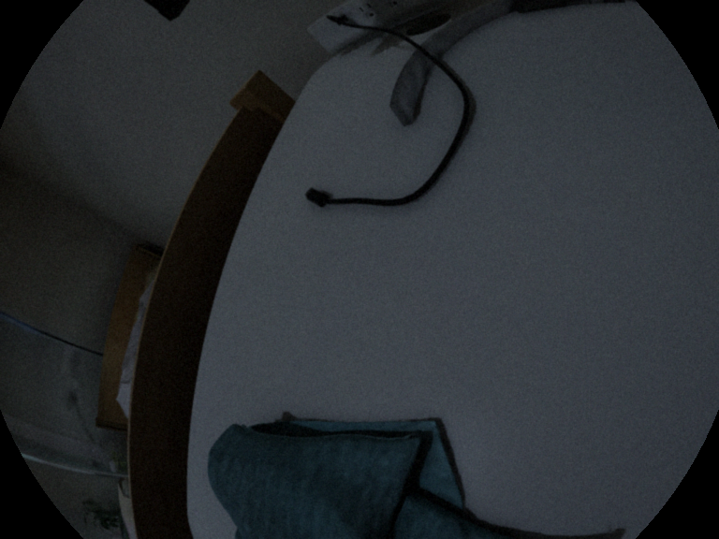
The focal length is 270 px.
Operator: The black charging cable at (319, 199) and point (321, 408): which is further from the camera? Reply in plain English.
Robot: The black charging cable at (319, 199) is the farther one.
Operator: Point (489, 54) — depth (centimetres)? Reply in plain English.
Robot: 14.4 centimetres.
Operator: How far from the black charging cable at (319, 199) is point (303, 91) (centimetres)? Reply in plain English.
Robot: Close to 29.7 centimetres.
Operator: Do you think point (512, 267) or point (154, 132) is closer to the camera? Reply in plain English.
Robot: It's point (512, 267).
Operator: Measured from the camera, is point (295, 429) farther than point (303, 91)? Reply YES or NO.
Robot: NO
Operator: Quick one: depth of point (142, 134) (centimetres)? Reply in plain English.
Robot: 58.4 centimetres or so.
